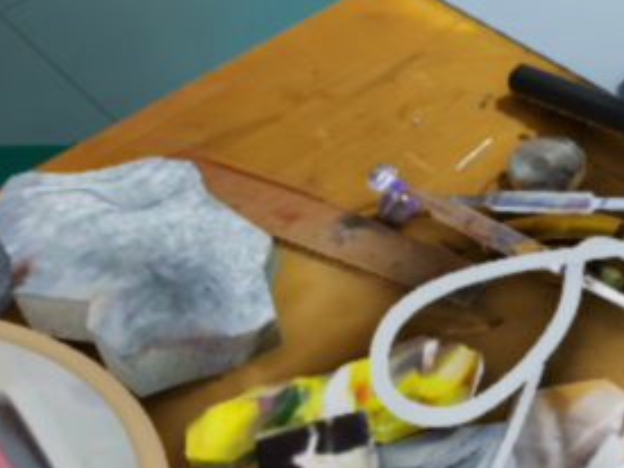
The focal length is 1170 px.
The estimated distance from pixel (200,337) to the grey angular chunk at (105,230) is 0.06 m.
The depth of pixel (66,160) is 0.48 m.
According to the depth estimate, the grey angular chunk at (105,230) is 0.41 m from the camera.
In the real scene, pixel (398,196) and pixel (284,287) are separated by 0.05 m, point to point.
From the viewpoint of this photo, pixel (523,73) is 0.44 m away.
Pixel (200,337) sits 0.37 m from the camera.
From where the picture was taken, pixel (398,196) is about 0.41 m away.
